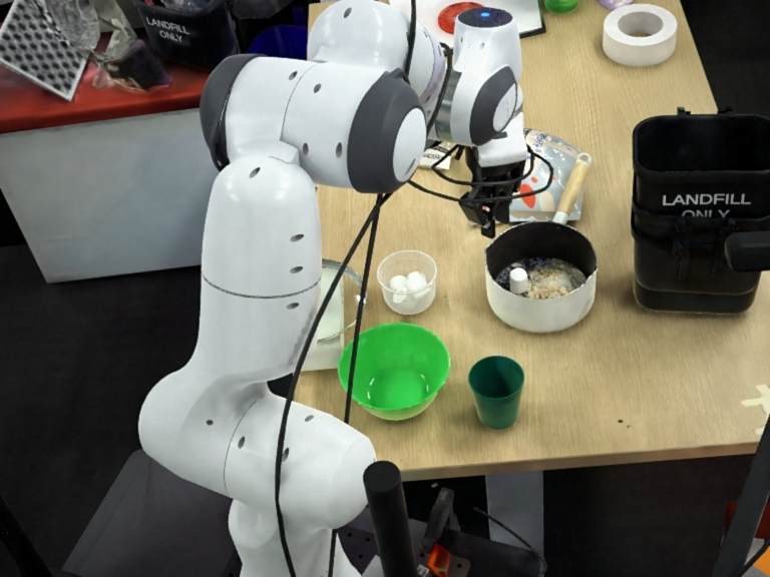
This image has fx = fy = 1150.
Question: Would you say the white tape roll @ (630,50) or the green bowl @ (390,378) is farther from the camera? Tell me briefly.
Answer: The white tape roll, by depth.

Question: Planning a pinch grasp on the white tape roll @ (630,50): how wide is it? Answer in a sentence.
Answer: It's about 0.13m across.

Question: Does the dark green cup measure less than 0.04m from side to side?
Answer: no

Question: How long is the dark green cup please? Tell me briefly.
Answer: Around 0.10m, longest side.

